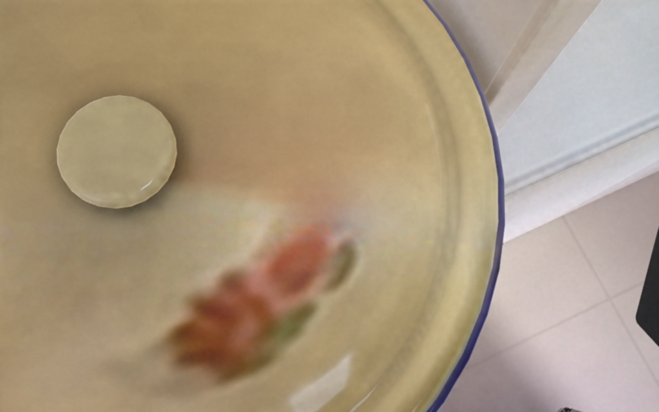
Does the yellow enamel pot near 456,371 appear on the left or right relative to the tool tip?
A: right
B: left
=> A
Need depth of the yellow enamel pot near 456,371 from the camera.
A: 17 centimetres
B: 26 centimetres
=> A
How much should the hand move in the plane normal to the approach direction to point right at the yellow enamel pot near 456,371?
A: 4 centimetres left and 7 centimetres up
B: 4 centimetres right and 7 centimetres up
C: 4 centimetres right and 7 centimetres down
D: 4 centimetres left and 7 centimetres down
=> C
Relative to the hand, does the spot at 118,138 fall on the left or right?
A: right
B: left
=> B
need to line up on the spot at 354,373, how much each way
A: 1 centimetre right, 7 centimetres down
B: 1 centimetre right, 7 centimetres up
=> A
